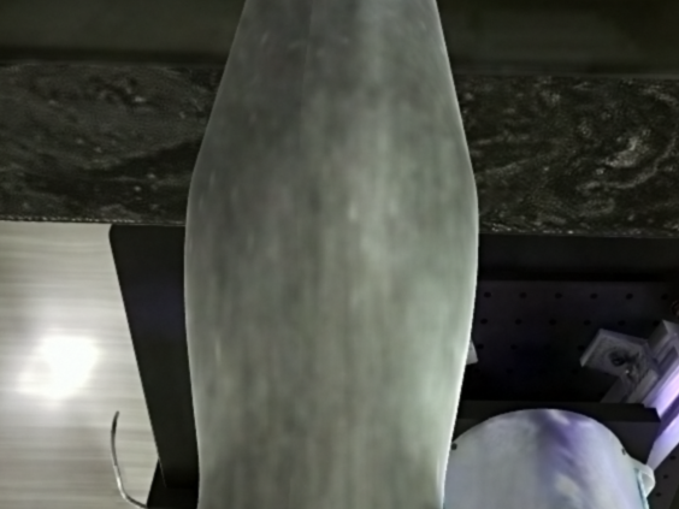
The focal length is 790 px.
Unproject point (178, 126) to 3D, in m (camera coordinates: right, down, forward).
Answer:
(-0.075, -0.060, 0.371)

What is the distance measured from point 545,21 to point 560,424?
10.97 inches

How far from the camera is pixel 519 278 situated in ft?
1.834

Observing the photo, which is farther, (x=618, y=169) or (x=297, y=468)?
(x=618, y=169)

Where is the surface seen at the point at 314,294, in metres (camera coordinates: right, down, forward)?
(-0.004, 0.007, 0.131)

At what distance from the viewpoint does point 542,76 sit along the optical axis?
351 mm

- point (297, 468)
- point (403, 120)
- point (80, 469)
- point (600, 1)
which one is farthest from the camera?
point (80, 469)

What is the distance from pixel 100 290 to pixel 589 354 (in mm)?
1158

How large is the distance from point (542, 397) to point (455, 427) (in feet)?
0.341

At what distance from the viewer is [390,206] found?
14.7cm

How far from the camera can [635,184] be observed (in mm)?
382

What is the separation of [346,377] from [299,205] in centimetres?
3.7

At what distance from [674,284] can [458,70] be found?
295 mm

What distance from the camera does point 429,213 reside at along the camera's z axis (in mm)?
152

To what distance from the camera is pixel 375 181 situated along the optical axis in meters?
0.150

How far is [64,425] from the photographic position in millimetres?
1776

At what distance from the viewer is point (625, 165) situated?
14.79 inches

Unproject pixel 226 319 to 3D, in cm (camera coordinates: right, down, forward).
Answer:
(-1.9, 1.1, 13.5)

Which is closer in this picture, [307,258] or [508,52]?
[307,258]

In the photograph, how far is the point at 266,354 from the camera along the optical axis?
0.126 m

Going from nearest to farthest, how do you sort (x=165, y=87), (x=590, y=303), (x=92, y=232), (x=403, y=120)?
1. (x=403, y=120)
2. (x=165, y=87)
3. (x=590, y=303)
4. (x=92, y=232)

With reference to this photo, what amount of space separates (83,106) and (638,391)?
1.399ft

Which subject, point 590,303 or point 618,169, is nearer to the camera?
point 618,169
